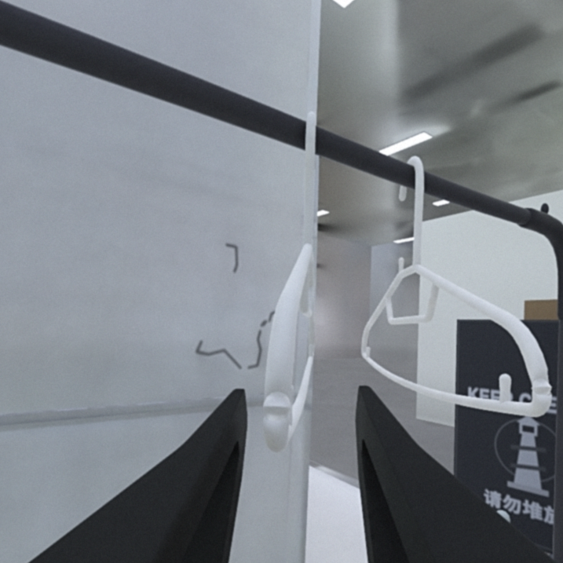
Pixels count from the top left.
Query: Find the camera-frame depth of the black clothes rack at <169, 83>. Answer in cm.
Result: 24.2 cm from the camera.
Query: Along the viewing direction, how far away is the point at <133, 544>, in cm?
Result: It's 5.6 cm away.
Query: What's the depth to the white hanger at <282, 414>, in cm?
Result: That's 10.1 cm.
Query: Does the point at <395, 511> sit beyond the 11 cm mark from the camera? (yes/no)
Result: no
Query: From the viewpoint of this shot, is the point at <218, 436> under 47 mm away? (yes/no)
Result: no
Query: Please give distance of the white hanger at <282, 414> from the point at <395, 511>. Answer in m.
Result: It comes to 0.040 m.
